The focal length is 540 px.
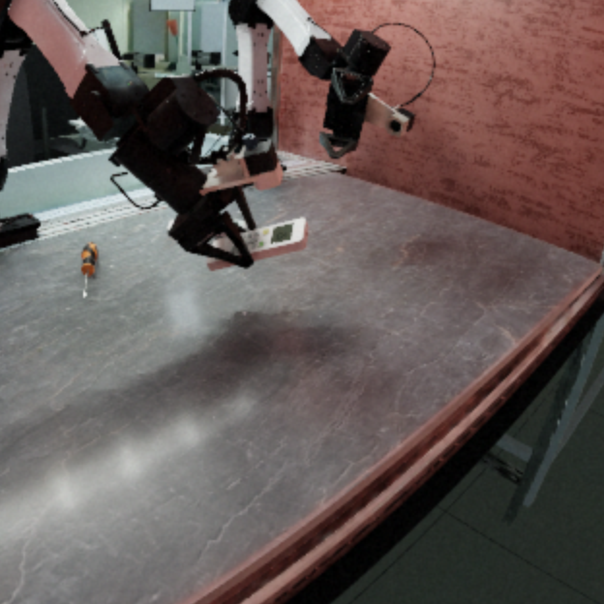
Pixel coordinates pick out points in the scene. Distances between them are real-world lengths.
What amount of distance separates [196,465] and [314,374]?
0.180 m

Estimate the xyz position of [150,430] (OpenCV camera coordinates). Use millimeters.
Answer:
(-140, 119, 476)

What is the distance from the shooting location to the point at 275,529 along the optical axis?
1.276 ft

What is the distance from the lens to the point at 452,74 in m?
1.107

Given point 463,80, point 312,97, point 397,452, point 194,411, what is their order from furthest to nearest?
point 312,97 > point 463,80 > point 194,411 > point 397,452

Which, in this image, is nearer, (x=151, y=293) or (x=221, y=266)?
(x=221, y=266)

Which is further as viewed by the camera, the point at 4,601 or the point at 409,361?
the point at 409,361

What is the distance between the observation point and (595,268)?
3.032ft

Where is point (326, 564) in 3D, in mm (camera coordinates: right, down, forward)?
(20, 210, 399)

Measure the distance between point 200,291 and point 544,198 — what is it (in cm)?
75.8

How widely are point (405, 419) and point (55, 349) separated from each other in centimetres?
39.6

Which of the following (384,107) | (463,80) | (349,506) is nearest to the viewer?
(349,506)

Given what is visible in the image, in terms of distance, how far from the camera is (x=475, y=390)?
1.915ft

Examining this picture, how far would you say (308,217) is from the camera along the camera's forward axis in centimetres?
102.9

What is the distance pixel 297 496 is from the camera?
421 millimetres

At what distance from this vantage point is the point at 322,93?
1.386 metres

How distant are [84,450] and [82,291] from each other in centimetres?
32.2

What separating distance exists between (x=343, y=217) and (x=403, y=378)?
1.727ft

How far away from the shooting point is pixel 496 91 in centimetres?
104.9

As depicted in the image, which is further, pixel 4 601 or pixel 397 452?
pixel 397 452

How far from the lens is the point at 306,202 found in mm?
1117

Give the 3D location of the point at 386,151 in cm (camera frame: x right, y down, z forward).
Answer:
(21.1, -37.4, 130.6)

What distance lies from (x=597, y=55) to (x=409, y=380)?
0.785m
